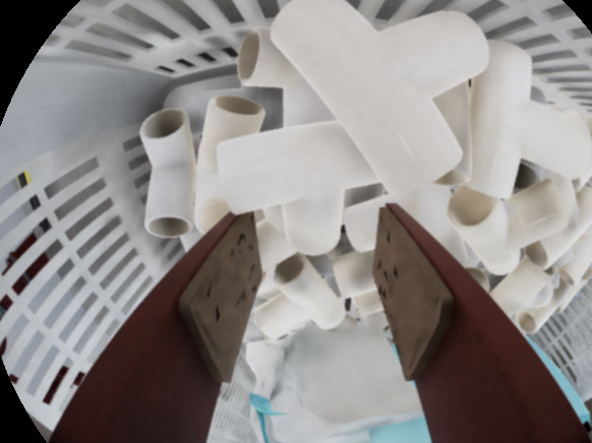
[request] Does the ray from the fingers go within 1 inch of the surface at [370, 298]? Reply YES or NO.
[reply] NO.
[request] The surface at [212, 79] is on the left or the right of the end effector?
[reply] left
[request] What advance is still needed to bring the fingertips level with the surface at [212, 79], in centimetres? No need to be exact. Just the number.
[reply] 4
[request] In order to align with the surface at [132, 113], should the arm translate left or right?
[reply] left
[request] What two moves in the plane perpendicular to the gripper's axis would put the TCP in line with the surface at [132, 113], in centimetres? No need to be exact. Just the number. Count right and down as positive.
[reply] -8, -5
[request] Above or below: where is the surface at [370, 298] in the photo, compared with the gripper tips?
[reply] Below.
